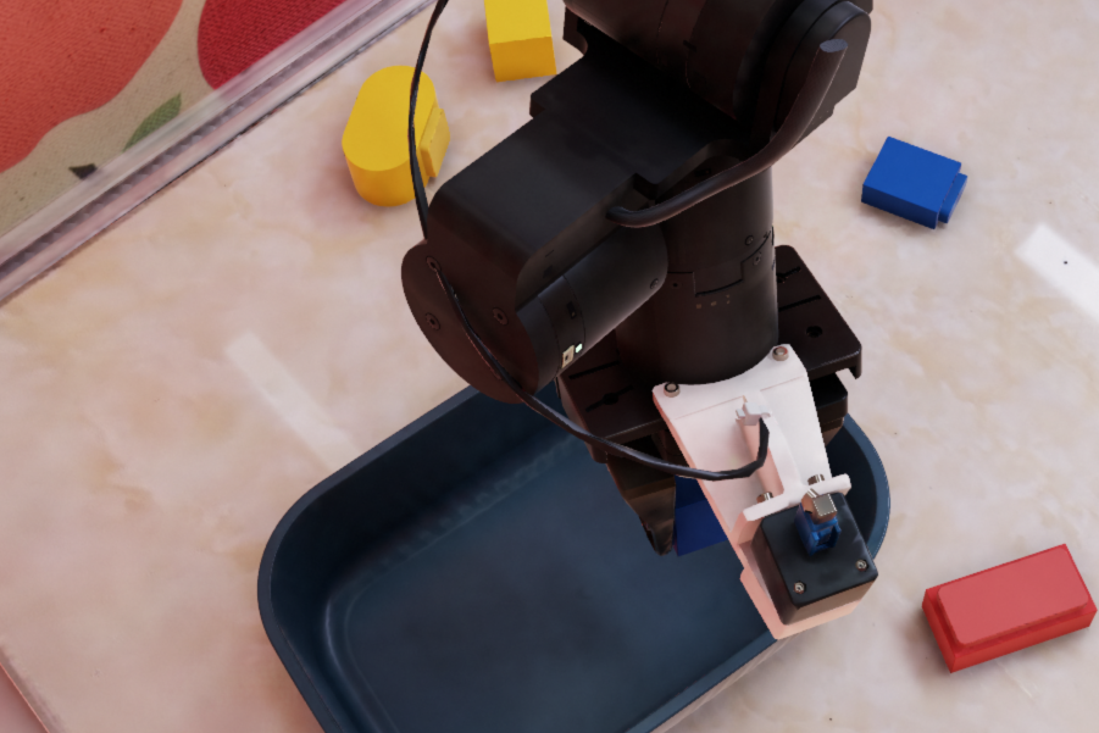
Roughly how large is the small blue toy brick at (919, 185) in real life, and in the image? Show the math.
Actual size: about 4.5 cm
Endpoints: (871, 167), (958, 200)
Apparent size = sqrt((958 - 871)^2 + (200 - 167)^2) = 93 px
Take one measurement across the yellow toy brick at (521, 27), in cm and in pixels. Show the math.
Actual size: about 3.2 cm
Endpoints: (487, 32), (549, 24)
Apparent size = sqrt((549 - 487)^2 + (32 - 24)^2) = 63 px
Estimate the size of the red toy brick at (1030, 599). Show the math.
Actual size: about 6.6 cm
Endpoints: (933, 632), (1084, 582)
Apparent size = sqrt((1084 - 933)^2 + (632 - 582)^2) = 159 px
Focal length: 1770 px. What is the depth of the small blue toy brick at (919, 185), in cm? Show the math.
Depth = focal length * actual size / apparent size = 1770 * 4.5 / 93 = 85.6 cm
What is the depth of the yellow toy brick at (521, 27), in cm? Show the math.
Depth = focal length * actual size / apparent size = 1770 * 3.2 / 63 = 89.9 cm
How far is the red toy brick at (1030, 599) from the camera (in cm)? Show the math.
Depth = focal length * actual size / apparent size = 1770 * 6.6 / 159 = 73.5 cm
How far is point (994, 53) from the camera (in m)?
0.910
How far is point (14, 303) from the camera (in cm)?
86.0
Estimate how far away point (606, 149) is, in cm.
51.0
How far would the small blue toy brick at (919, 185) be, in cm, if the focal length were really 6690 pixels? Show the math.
Depth = focal length * actual size / apparent size = 6690 * 4.5 / 93 = 323.7 cm
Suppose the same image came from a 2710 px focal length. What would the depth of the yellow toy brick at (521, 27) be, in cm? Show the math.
Depth = focal length * actual size / apparent size = 2710 * 3.2 / 63 = 137.7 cm
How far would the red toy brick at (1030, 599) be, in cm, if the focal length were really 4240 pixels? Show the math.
Depth = focal length * actual size / apparent size = 4240 * 6.6 / 159 = 176.0 cm
